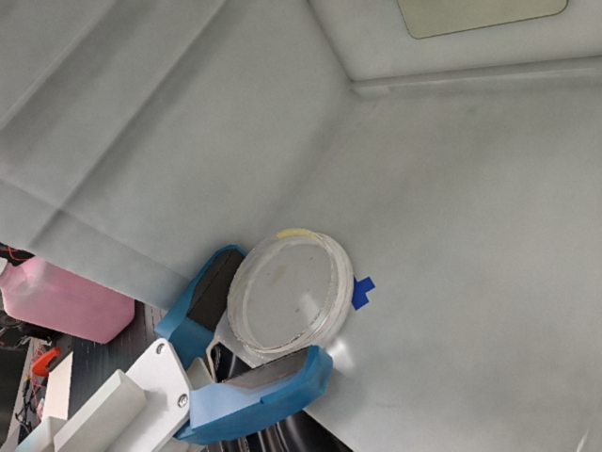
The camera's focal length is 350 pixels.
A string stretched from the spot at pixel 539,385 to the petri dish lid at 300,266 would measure 5.7 inches.
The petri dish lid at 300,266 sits 9.6 inches from the camera.
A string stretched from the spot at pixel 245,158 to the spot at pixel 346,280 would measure 5.2 inches.
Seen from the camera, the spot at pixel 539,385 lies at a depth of 6.2 inches.
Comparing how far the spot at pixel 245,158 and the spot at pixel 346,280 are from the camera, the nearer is the spot at pixel 346,280.
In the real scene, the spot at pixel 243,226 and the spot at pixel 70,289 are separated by 12.1 inches, point to point.
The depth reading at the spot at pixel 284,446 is 11.2 inches.
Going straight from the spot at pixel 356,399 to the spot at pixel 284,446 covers 5.0 inches.
